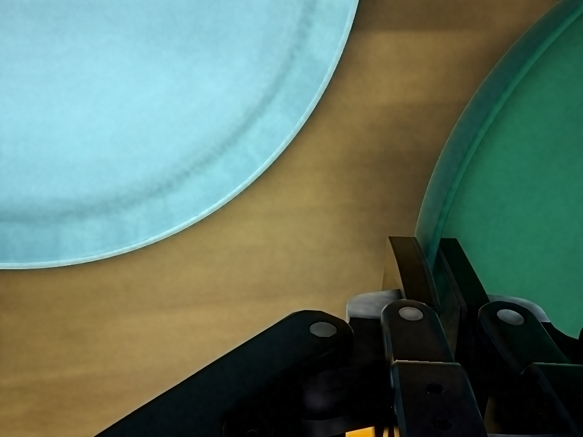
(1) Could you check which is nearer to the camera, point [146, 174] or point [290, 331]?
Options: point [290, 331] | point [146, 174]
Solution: point [290, 331]
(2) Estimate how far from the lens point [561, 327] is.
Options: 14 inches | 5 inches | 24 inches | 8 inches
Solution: 8 inches
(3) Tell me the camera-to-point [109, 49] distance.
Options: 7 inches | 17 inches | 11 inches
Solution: 7 inches
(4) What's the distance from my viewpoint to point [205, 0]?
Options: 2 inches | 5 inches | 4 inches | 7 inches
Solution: 7 inches
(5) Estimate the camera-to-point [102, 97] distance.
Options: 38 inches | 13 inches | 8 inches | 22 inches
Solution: 8 inches
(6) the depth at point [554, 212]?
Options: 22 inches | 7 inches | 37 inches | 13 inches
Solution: 7 inches
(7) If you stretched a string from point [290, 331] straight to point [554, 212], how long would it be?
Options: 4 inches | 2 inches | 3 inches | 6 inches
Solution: 4 inches
